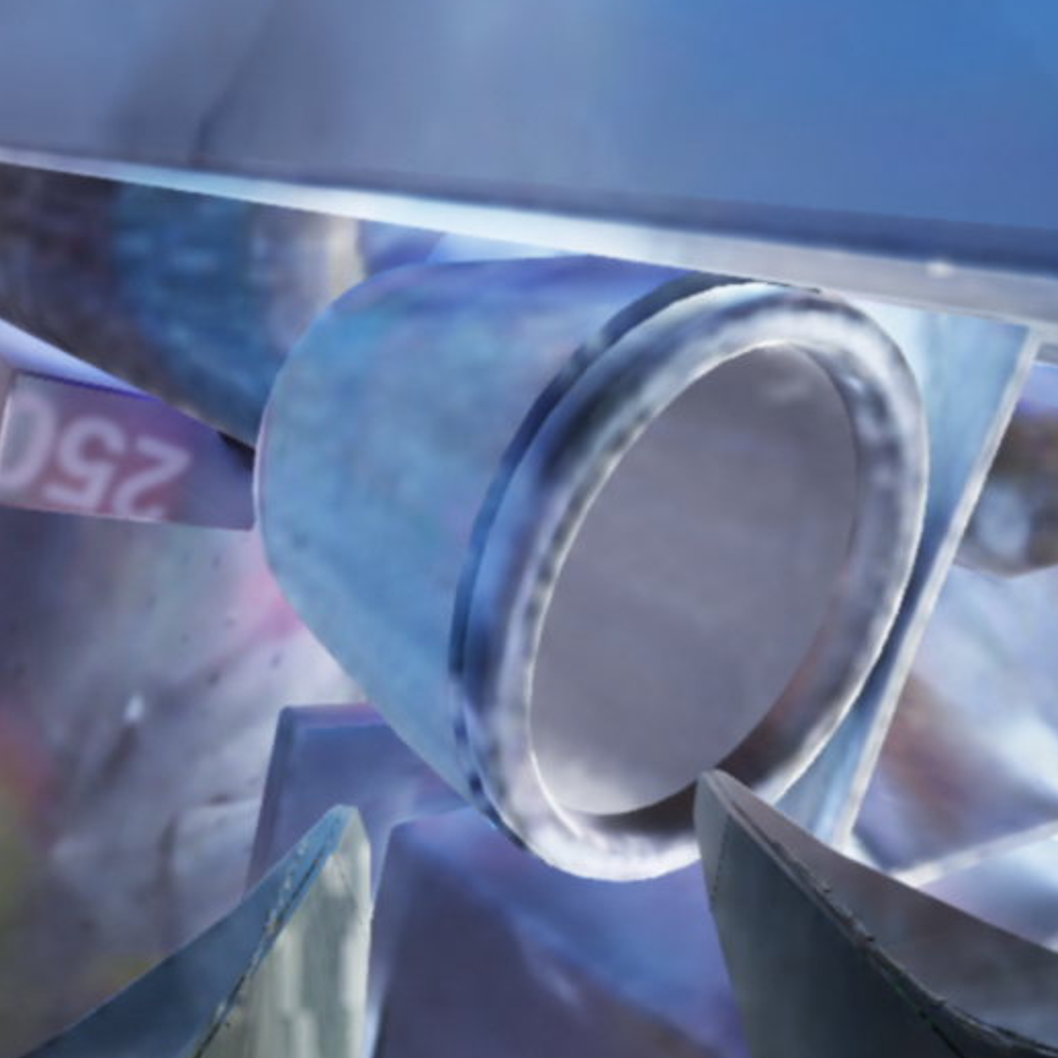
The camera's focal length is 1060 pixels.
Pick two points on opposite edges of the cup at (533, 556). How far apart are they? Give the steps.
Physical size ≈ 13.9 cm
Endpoints: (255, 513), (895, 612)
Size in pixels = √((895 − 255)² + (612 − 513)²) = 648 px
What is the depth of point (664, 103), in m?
0.10
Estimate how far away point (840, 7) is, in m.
0.09
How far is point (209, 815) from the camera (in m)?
0.60
